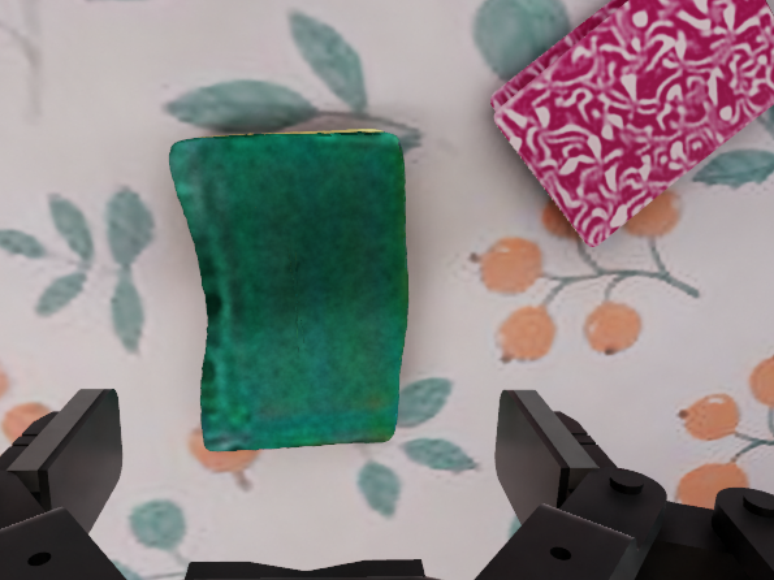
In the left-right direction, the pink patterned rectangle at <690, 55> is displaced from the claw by 4.7in to the right.
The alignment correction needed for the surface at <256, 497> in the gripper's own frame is 0.9in to the left and 2.8in down.
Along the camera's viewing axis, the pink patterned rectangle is 8.0in out.
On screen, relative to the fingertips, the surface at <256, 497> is lower.
